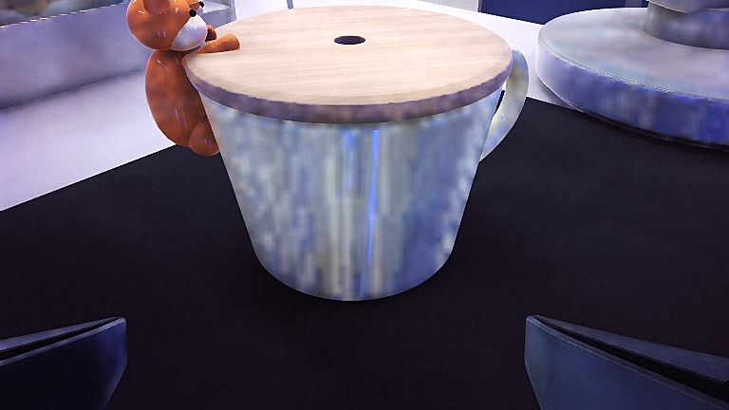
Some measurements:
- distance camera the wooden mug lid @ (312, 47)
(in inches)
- approximately 6.3 in
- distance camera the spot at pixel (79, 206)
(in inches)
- approximately 9.0 in
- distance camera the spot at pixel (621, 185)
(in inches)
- approximately 9.6 in
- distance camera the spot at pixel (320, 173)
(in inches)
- approximately 5.5 in
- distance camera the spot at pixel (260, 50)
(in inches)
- approximately 6.3 in
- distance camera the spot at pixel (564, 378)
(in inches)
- approximately 3.7 in
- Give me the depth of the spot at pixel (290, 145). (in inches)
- approximately 5.4 in
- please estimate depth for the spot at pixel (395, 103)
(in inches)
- approximately 5.0 in
